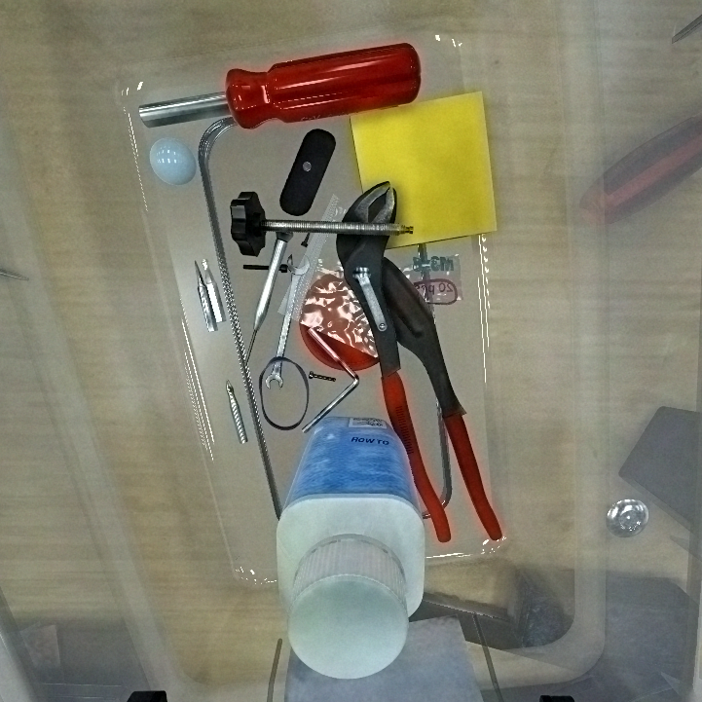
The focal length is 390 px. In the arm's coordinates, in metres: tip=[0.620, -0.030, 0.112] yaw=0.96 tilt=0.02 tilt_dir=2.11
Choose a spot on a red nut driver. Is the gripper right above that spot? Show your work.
Red nut driver: pixel (369, 89)
Where the gripper would land: (356, 613)
Gap right in the image ≈ 0.005 m
Gap up in the image ≈ 0.209 m
Image right, in the arm's axes = (cos(yaw), sin(yaw)) = (cos(0.96), sin(0.96)) = (0.574, 0.819)
Image up, in the arm's axes = (-sin(yaw), cos(yaw)) = (-0.819, 0.574)
Move = gap right * image right + gap up * image up = 0.005 * (0.574, 0.819) + 0.209 * (-0.819, 0.574) = (-0.168, 0.124) m
Goal = tip + move = (0.620, -0.030) + (-0.168, 0.124) = (0.452, 0.094) m
Length of the move = sqrt((-0.168)^2 + 0.124^2) = 0.209 m
Lined up (within 0.02 m)? 0.209 >= 0.02, so no
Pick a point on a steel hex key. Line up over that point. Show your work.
Steel hex key: pixel (345, 393)
Where the gripper would land: (356, 613)
Gap right in the image ≈ -0.011 m
Gap up in the image ≈ 0.036 m
Image right, in the arm's axes = (cos(yaw), sin(yaw)) = (cos(0.96), sin(0.96)) = (0.574, 0.819)
Image up, in the arm's axes = (-sin(yaw), cos(yaw)) = (-0.819, 0.574)
Move = gap right * image right + gap up * image up = -0.011 * (0.574, 0.819) + 0.036 * (-0.819, 0.574) = (-0.036, 0.012) m
Goal = tip + move = (0.620, -0.030) + (-0.036, 0.012) = (0.584, -0.018) m
Length of the move = sqrt((-0.036)^2 + 0.012^2) = 0.038 m
Already lined up (within 0.02 m)? 0.038 >= 0.02, so no
